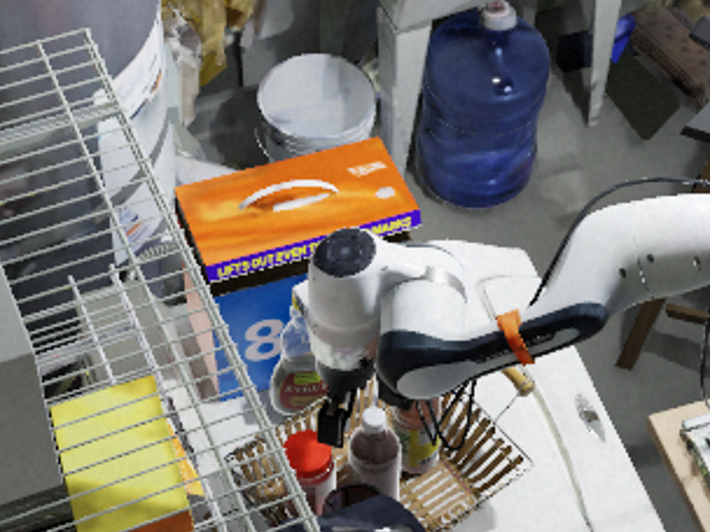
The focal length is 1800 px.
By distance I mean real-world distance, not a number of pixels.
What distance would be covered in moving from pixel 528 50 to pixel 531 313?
6.044 ft

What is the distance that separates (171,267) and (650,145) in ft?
5.231

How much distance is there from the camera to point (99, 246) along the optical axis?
2655mm

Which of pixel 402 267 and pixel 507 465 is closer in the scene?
pixel 402 267

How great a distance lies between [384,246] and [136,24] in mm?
637

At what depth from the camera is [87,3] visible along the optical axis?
7.606 feet

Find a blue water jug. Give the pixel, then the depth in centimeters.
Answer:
(496,103), 366.6 centimeters

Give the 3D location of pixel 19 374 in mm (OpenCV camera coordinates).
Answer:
(-270, 88, 1480)

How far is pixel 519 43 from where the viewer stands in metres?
3.689

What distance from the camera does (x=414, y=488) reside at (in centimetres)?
242.2

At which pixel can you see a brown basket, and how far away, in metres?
[458, 509], 2.399 metres

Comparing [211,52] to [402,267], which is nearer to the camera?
[402,267]

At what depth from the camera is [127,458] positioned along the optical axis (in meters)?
1.936

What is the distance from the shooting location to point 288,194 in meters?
2.373

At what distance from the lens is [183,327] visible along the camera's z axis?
8.499 ft

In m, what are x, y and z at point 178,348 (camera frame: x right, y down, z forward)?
(-0.246, 0.116, 2.546)

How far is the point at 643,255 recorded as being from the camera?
1.902 m

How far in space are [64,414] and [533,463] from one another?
2.164ft
